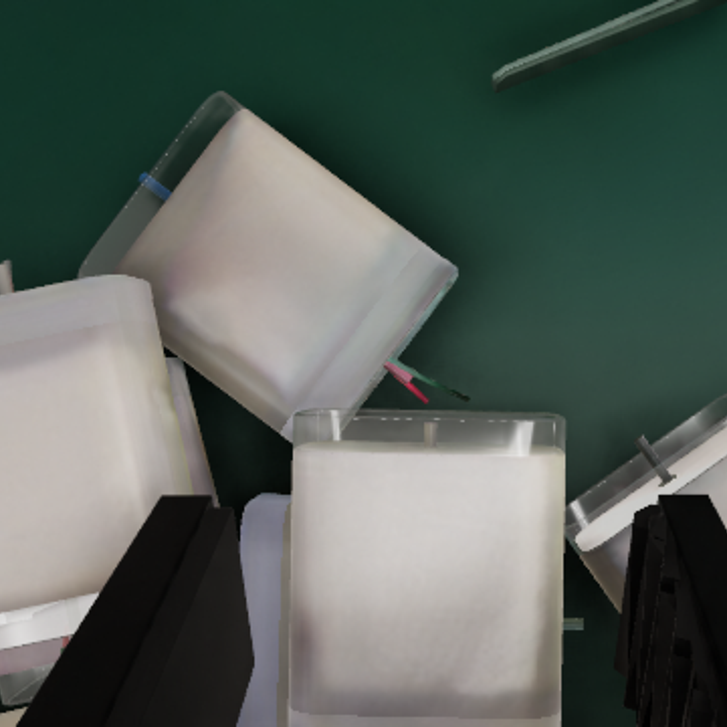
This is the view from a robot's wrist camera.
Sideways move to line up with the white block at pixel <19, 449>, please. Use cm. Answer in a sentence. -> The lateral shift required before the jaws line up with the white block at pixel <19, 449> is 6.1 centimetres to the left.
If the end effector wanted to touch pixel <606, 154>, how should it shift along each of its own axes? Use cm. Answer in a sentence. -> In the end effector's own frame, reaching pixel <606, 154> takes a move of 3.1 centimetres to the right, 4.4 centimetres up and 7.0 centimetres forward.
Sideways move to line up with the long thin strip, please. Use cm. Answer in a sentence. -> The lateral shift required before the jaws line up with the long thin strip is 4.4 centimetres to the right.
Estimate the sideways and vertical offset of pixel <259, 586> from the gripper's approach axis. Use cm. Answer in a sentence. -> To center pixel <259, 586> on the tool axis, the gripper moves 3.0 centimetres to the left and 1.8 centimetres down.
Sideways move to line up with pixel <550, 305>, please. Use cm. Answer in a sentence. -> The lateral shift required before the jaws line up with pixel <550, 305> is 2.0 centimetres to the right.
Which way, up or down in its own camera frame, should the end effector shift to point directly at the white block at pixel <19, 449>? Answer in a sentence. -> Seen from the hand camera, aiming at the white block at pixel <19, 449> calls for a shift up.
